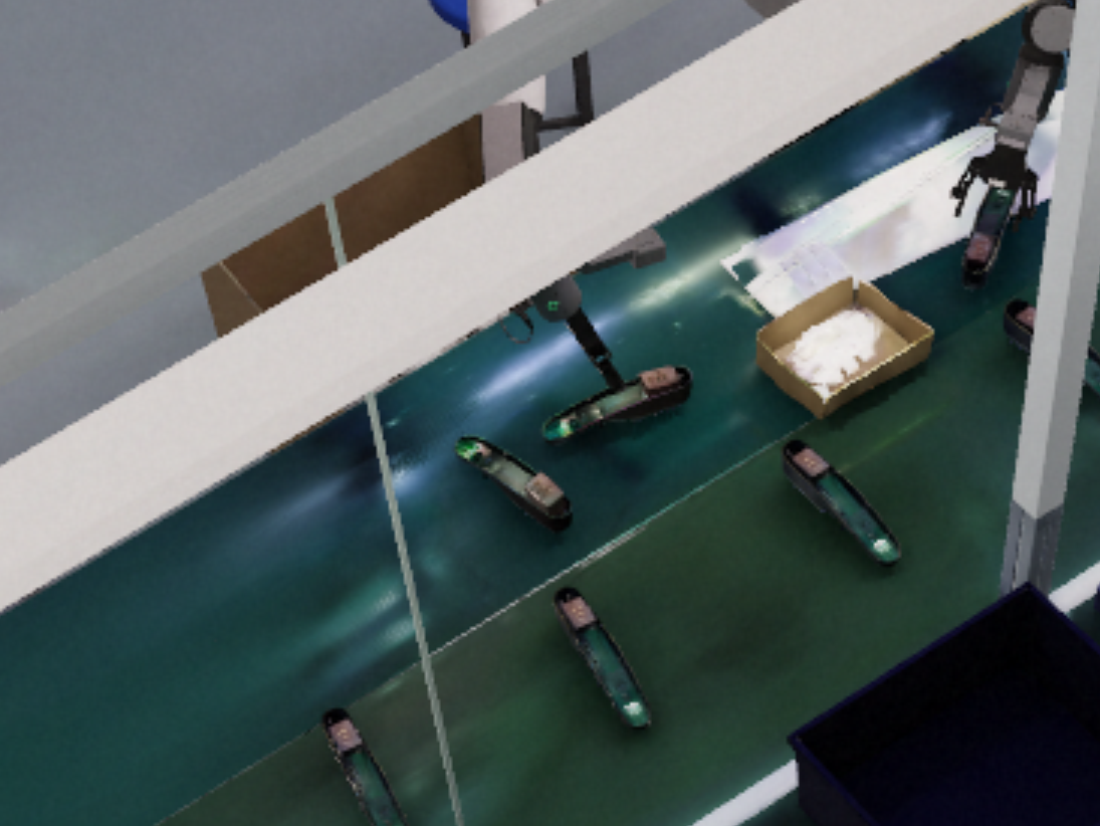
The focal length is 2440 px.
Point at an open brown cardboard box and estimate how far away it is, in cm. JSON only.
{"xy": [887, 363], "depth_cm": 313.0}
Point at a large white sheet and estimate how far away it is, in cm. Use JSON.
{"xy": [923, 164], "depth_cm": 336.9}
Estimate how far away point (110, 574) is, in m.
3.230
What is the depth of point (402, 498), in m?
3.212
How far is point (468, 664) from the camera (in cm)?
305.3
